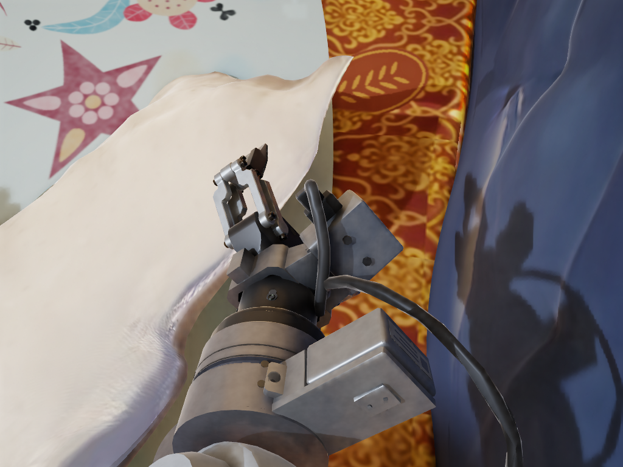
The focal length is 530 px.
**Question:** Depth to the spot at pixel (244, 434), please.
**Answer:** 24.6 cm

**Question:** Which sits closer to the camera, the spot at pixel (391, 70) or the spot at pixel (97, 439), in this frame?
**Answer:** the spot at pixel (97, 439)

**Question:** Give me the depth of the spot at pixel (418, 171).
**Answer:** 73.4 cm

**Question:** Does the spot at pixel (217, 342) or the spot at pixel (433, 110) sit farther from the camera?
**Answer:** the spot at pixel (433, 110)

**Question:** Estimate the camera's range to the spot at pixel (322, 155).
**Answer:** 71.9 cm

